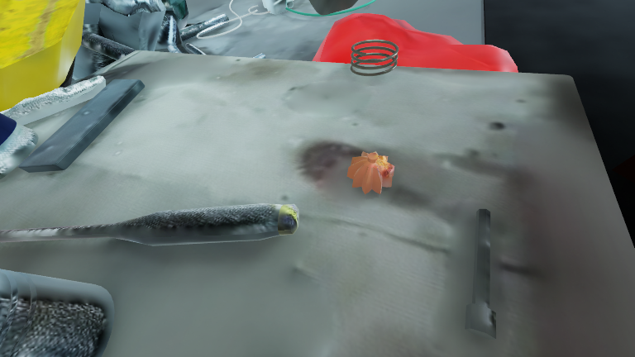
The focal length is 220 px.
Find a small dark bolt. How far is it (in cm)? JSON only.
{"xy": [484, 321], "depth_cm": 8.6}
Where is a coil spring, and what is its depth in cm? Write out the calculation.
Position in the image: (393, 67)
Endpoints: (351, 57), (397, 57)
Size in pixels = 397 − 351 = 46 px
Actual size ≈ 4.2 cm
Distance = focal length × actual size / size in pixels = 220 × 4.2 / 46 = 20.1 cm
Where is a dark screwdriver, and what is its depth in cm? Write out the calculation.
Position in the image: (149, 225)
Endpoints: (148, 214), (151, 245)
Size in pixels = √((151 − 148)² + (245 − 214)²) = 31 px
Actual size ≈ 1.8 cm
Distance = focal length × actual size / size in pixels = 220 × 1.8 / 31 = 12.8 cm
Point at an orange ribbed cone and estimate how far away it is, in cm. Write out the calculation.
Position in the image: (375, 169)
Endpoints: (347, 172), (393, 172)
Size in pixels = 393 − 347 = 46 px
Actual size ≈ 2.9 cm
Distance = focal length × actual size / size in pixels = 220 × 2.9 / 46 = 13.9 cm
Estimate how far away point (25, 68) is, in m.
0.243
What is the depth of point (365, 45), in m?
0.326
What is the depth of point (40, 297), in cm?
9.1
